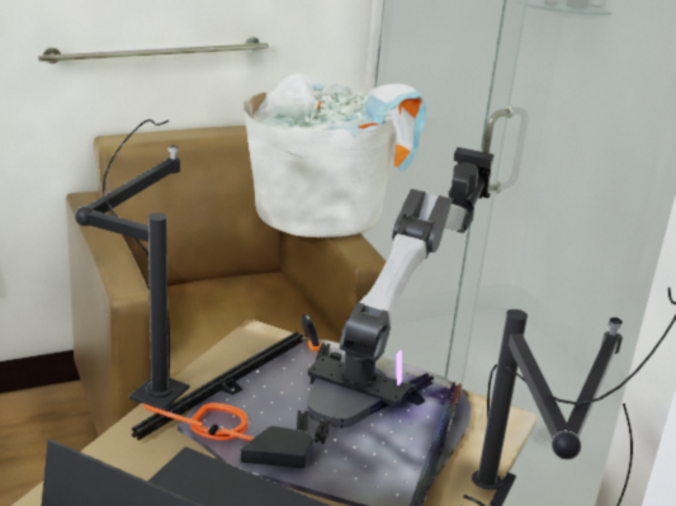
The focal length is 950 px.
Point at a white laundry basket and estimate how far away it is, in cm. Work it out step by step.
Position in the image: (345, 185)
Edges: (251, 158), (386, 182)
Size in pixels = √((386 − 251)² + (182 − 158)²) = 137 px
Real size ≈ 39.0 cm
Distance from the camera = focal length × real size / size in pixels = 950 × 39.0 / 137 = 270.4 cm
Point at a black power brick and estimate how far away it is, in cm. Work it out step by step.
Position in the image: (288, 440)
Edges: (247, 443), (313, 449)
Size in pixels = √((313 − 247)² + (449 − 443)²) = 66 px
Real size ≈ 12.0 cm
Distance from the camera = focal length × real size / size in pixels = 950 × 12.0 / 66 = 172.7 cm
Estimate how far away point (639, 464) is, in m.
1.908
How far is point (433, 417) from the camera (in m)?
1.855
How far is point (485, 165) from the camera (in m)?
2.259
